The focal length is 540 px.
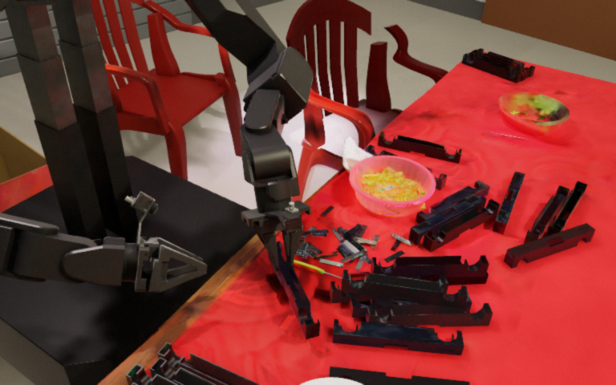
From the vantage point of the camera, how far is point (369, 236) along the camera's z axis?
40.21 inches

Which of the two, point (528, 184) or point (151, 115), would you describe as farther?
point (151, 115)

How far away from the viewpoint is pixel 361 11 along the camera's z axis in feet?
5.700

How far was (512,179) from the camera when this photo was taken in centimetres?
113.9

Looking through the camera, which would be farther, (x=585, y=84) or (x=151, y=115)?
(x=151, y=115)

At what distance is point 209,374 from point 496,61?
133.2 cm

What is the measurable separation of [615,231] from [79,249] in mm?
963

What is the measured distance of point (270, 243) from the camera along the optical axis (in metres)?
0.853

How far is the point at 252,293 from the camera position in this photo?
89.5cm

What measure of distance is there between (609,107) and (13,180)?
5.397 feet

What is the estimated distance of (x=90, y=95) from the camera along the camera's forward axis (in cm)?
114.4

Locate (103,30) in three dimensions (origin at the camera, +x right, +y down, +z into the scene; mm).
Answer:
(-696, -549, 1844)

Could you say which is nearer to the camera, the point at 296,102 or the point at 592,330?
the point at 592,330

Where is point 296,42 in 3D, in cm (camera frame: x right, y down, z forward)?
(-3.4, -43.4, 157.6)

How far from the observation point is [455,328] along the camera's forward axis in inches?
33.36

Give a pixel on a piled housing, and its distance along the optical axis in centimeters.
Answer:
(453, 317), 83.6 centimeters

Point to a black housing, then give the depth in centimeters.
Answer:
(299, 302), 85.6 centimeters

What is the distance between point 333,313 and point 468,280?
0.793 feet

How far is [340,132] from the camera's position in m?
1.718
